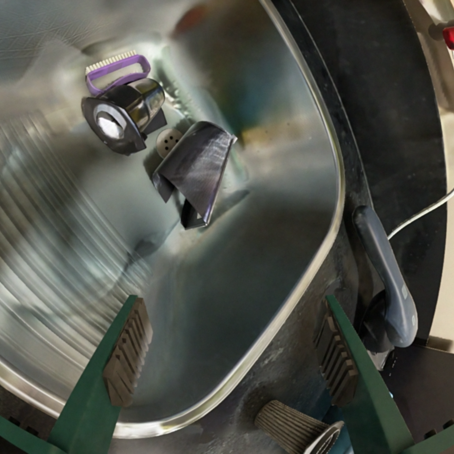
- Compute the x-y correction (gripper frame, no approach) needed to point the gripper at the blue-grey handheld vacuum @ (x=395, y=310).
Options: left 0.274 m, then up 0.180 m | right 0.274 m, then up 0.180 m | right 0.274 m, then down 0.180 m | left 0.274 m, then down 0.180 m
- right 0.274 m, then down 0.180 m
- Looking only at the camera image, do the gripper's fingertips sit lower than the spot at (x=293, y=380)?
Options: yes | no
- no
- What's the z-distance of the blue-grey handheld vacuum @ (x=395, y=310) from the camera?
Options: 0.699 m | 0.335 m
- 0.335 m
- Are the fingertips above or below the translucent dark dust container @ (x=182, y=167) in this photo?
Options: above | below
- below
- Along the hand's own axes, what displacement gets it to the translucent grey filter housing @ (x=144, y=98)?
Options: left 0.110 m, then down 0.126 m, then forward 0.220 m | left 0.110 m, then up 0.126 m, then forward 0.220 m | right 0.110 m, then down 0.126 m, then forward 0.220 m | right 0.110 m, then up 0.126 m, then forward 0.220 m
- left 0.110 m, then up 0.126 m, then forward 0.220 m
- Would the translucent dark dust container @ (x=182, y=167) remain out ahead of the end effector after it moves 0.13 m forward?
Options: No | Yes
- Yes
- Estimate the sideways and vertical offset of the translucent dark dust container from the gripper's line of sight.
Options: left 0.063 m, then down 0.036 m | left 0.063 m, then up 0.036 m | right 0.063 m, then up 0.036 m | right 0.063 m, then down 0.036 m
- left 0.063 m, then up 0.036 m
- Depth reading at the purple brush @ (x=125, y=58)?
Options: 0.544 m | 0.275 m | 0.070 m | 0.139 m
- 0.275 m
